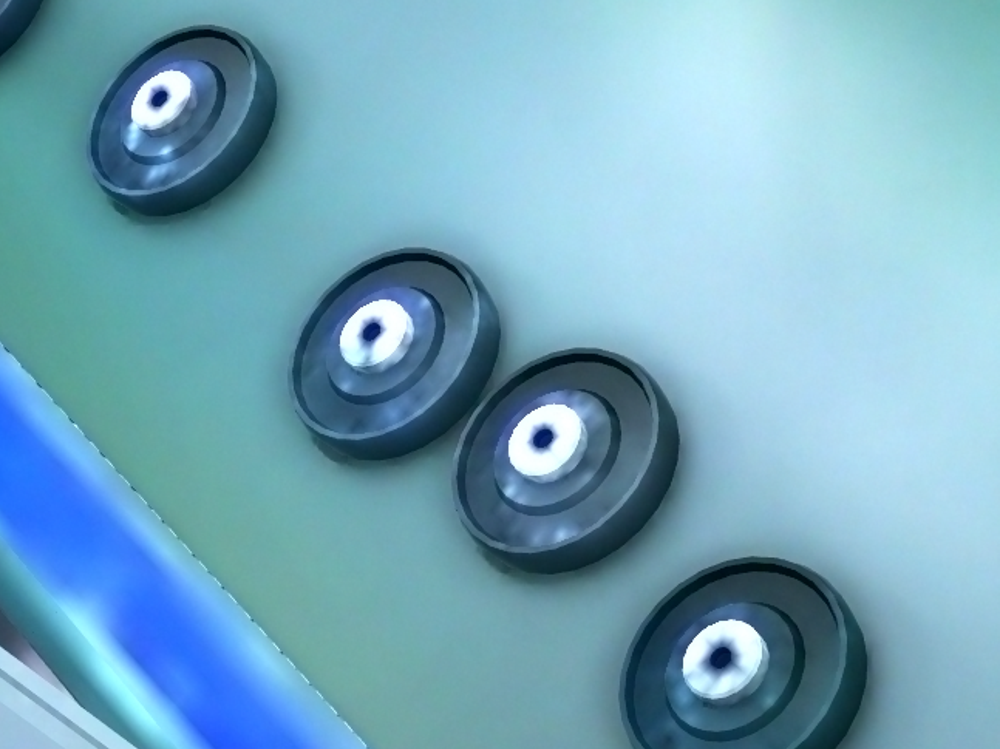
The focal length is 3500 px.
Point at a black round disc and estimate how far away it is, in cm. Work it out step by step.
Position in the image: (169, 164)
Edges: (108, 194), (254, 47)
Span in pixels = √((254 - 108)² + (194 - 47)²) = 207 px
Actual span ≈ 7.5 cm
Depth = focal length × actual span / span in pixels = 3500 × 7.5 / 207 = 126.8 cm
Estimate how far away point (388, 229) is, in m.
1.210
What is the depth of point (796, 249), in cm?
111.3
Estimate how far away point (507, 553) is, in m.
1.095
